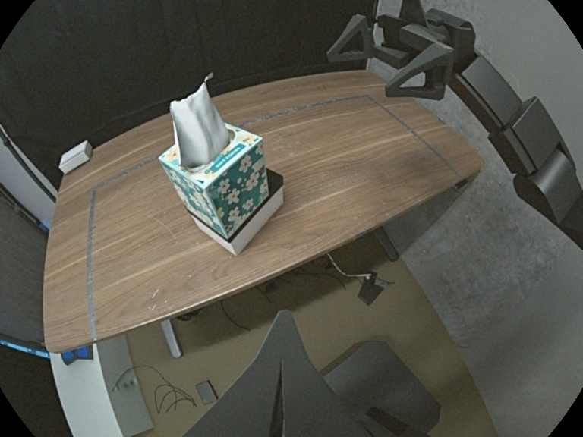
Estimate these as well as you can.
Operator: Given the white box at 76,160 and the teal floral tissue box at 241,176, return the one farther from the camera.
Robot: The white box.
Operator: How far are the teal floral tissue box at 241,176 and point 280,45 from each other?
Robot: 73.7 centimeters.
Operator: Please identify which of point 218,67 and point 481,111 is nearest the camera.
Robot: Point 481,111.
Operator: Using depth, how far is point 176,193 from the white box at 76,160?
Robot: 55.5 centimeters.
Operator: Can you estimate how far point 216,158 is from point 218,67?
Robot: 65.6 centimeters.
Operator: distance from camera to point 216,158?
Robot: 28.5 centimeters.
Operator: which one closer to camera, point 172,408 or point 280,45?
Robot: Point 280,45.
